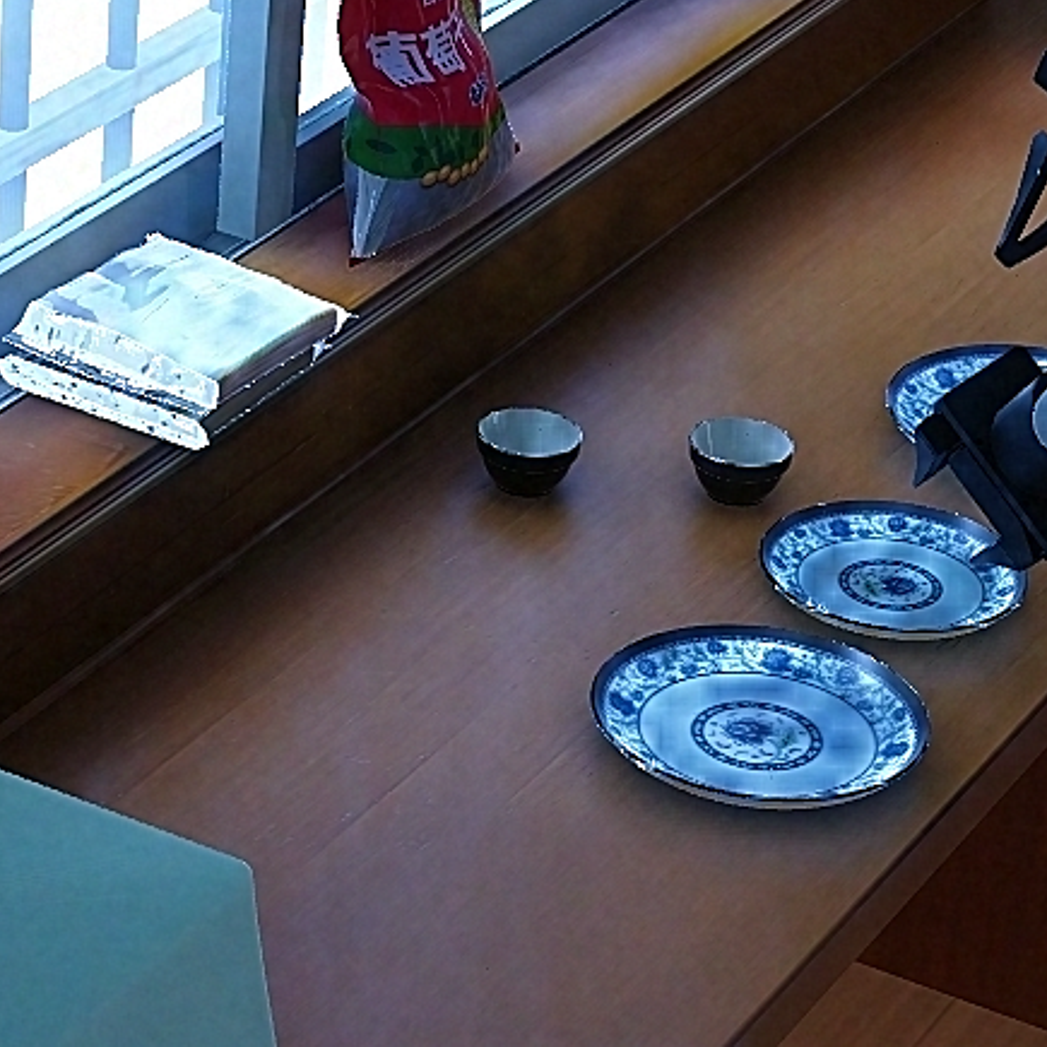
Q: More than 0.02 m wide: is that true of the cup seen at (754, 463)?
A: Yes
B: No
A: A
